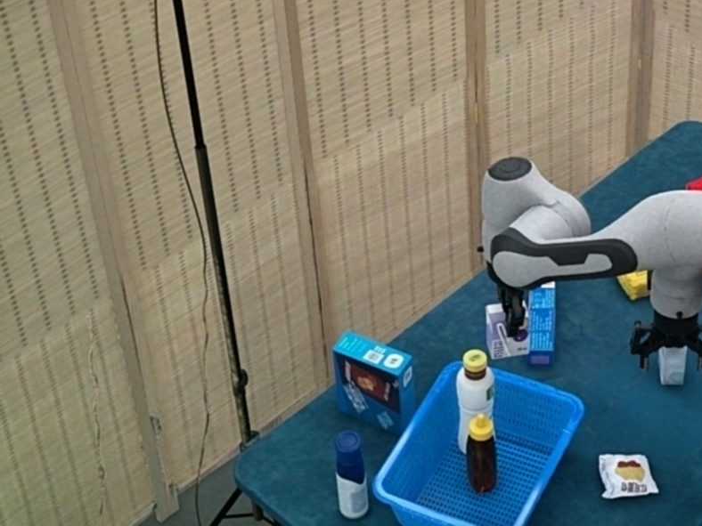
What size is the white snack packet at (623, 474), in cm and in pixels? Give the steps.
True size ≈ 8.6 cm
Edges: (601, 477), (650, 472)
Size in the image = √((650 - 601)² + (477 - 472)²) = 49 px
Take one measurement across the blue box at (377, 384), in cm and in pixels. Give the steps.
True size ≈ 15.8 cm
Edges: (334, 367), (415, 399)
Size in the image = √((415 - 334)² + (399 - 367)²) = 87 px
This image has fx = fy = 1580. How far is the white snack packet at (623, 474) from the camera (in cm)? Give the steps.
Depth = focal length · true size / size in the image = 1580 · 8.6 / 49 = 277.3 cm
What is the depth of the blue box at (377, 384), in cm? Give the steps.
Depth = focal length · true size / size in the image = 1580 · 15.8 / 87 = 286.9 cm
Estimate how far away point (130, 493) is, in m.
3.532
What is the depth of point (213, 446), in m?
3.678
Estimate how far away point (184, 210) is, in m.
3.255
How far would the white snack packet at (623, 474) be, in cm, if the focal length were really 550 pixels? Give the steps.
Depth = focal length · true size / size in the image = 550 · 8.6 / 49 = 96.5 cm
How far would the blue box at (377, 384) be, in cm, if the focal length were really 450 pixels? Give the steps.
Depth = focal length · true size / size in the image = 450 · 15.8 / 87 = 81.7 cm
